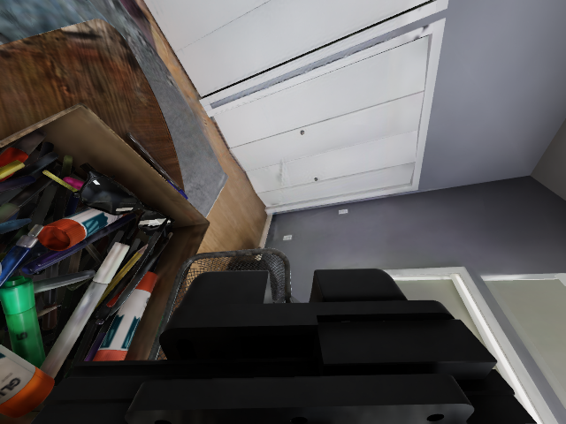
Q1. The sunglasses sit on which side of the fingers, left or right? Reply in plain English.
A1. The sunglasses are positioned to the gripper's left.

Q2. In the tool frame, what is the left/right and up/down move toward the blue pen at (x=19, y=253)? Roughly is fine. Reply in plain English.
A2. To center the blue pen at (x=19, y=253) on the tool axis, the gripper moves 22 cm left and 3 cm up.

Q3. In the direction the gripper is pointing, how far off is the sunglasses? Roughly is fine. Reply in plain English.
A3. The approach depth from the fingertips to the sunglasses is about 10 cm.

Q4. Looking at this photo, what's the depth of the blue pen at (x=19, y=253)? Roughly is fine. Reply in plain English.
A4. The camera sees the blue pen at (x=19, y=253) at a depth of 16 cm.

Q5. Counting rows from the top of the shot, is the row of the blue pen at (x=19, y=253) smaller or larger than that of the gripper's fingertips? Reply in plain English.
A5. The row number is smaller for the blue pen at (x=19, y=253).

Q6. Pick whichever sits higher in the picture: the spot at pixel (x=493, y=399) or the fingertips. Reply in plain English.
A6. The fingertips are higher in the picture.

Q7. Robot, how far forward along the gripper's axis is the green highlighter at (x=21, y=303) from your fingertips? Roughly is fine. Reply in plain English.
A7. Counting only the direction the gripper points, the green highlighter at (x=21, y=303) is ahead of the jaw tips by 1 cm.

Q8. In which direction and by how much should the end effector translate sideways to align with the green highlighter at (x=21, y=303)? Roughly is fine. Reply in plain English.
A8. Lining my fingers up with the green highlighter at (x=21, y=303) takes a sideways move of 23 cm left.

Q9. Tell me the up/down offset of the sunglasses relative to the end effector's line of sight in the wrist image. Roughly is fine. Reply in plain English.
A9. According to the wrist camera, the sunglasses sit relative to the claw's center line at 4 cm up.

